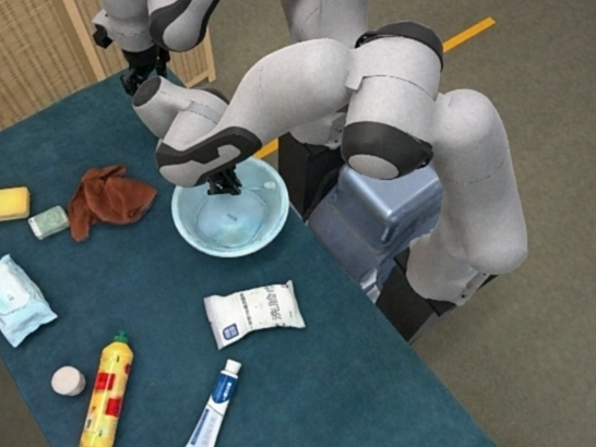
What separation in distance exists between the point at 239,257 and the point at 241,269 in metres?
0.03

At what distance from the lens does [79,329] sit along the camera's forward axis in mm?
1178

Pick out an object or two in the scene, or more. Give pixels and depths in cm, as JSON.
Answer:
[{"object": "light blue wet wipes pack", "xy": [20, 296], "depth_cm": 114.0}, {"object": "white pack", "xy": [227, 329], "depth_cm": 116.0}, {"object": "brown cloth", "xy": [96, 193], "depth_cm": 129.5}, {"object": "yellow bottle", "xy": [100, 437], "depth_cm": 103.0}]

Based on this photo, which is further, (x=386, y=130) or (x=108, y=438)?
(x=108, y=438)

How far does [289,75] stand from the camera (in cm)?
70.8

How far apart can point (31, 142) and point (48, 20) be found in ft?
1.75

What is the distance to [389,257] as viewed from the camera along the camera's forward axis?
143.9 centimetres

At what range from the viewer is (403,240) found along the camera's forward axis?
4.621ft

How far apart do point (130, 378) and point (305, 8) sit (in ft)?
2.75

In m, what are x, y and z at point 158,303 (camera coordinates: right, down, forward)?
(-0.308, 0.178, 1.210)

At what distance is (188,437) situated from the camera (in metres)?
1.09

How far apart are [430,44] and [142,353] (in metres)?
0.85

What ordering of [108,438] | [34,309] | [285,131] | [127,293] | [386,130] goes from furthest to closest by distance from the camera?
[127,293]
[34,309]
[108,438]
[285,131]
[386,130]

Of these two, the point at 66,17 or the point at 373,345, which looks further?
the point at 66,17

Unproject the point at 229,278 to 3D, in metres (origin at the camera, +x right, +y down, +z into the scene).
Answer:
(-0.155, 0.126, 1.242)

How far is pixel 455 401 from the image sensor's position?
1.13 meters

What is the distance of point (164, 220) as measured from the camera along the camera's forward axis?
1.30 meters

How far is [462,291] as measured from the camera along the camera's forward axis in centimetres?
122.3
